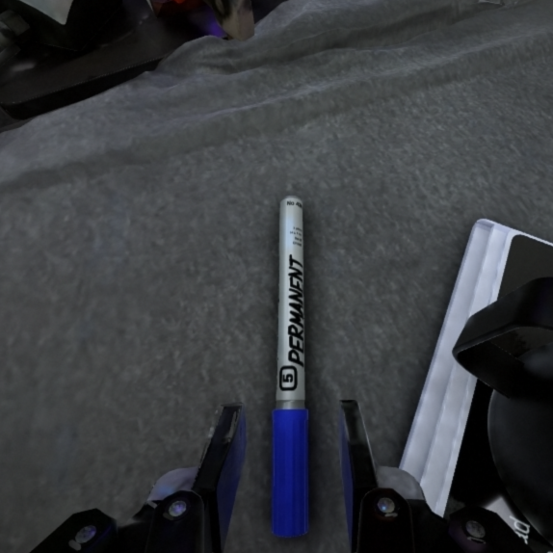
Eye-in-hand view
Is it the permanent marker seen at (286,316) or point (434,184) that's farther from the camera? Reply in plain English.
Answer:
Depth comparison of the permanent marker seen at (286,316) and point (434,184): the farther is point (434,184).
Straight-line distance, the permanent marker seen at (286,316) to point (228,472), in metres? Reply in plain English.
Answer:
From the permanent marker seen at (286,316) to point (228,472) it is 0.08 metres.
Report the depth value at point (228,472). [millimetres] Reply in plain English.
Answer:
From the viewpoint of this photo, point (228,472) is 113 millimetres away.
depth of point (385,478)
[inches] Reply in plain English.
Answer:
Relative to the camera, point (385,478) sits at a depth of 4 inches.
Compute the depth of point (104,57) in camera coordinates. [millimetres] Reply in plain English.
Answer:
The camera is separated from point (104,57) by 280 millimetres.
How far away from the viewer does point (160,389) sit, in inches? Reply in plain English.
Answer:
From where the picture was taken, point (160,389) is about 7 inches away.
